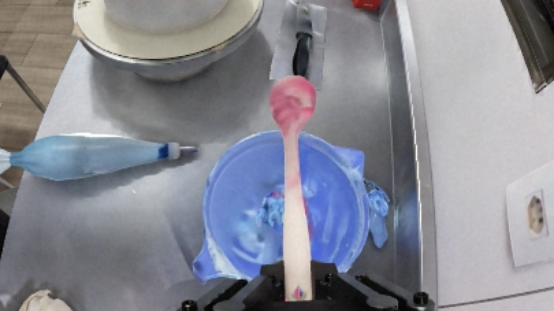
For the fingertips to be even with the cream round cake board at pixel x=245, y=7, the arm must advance 27.4 centimetres.
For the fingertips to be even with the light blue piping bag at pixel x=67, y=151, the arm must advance 19.7 centimetres.
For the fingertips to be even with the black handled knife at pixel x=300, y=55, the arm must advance 37.5 centimetres.
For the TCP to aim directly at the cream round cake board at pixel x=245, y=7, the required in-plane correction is 6.3 centimetres to the left and 28.6 centimetres up.
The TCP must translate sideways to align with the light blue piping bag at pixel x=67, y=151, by 29.0 centimetres to the left.
